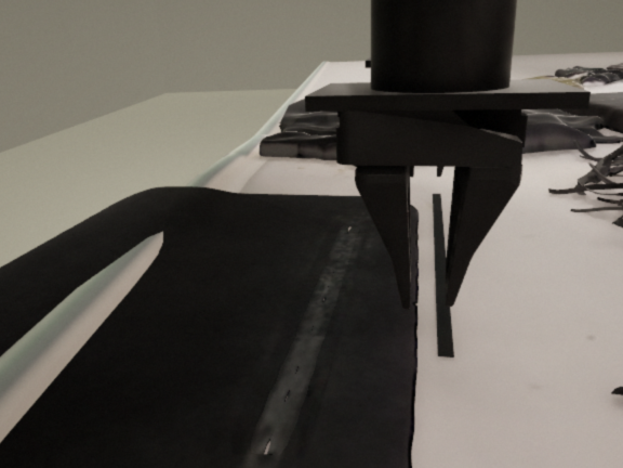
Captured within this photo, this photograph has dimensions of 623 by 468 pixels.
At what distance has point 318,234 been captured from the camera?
1.426 ft

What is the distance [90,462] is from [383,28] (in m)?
0.203

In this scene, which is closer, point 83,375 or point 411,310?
point 83,375

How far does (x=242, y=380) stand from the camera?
25.5 centimetres

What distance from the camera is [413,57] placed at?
0.654 feet

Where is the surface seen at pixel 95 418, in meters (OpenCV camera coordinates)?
(-0.094, 0.080, 0.234)

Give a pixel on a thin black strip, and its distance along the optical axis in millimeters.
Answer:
[439,261], 375 millimeters

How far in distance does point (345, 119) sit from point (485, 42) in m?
0.058

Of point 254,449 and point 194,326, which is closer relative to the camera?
point 254,449

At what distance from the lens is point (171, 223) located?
1.519 ft

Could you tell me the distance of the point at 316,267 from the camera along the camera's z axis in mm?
375

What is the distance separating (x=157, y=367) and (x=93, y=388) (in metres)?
0.030

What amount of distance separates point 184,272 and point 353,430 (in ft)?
0.640

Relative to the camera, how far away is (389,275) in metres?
0.357

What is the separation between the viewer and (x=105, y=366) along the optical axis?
27.1 cm

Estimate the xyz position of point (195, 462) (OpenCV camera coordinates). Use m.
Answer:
(-0.045, 0.088, 0.207)

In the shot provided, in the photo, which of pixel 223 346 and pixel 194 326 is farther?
pixel 194 326

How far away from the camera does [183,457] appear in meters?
0.210
